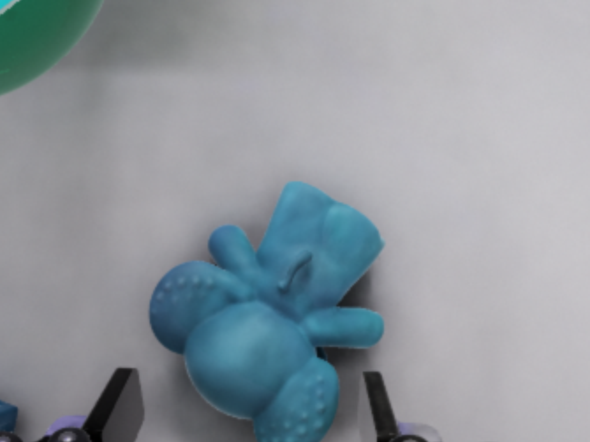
What advance is still needed to bring the fingertips level with the surface at <435, 71>, in cm? Use a full sentence.
In the gripper's forward direction, the gap from the tips to the surface at <435, 71> measures 7.9 cm.
how much left or right till im lined up with the surface at <331, 139>
Use cm. Use a full sentence.
Centering the tool tip on the surface at <331, 139> calls for a sideways translation of 3.2 cm to the right.
Project the fingertip-to-surface at <331, 139> vector onto the approach axis: how long is it, in cm? Use a full sentence.
Along the tool axis, the surface at <331, 139> sits beyond the tool tip by 5.9 cm.
With respect to the gripper, is the surface at <435, 71> located on the left or on the right? Use a full sentence.
Compared with the jaws, the surface at <435, 71> is off to the right.
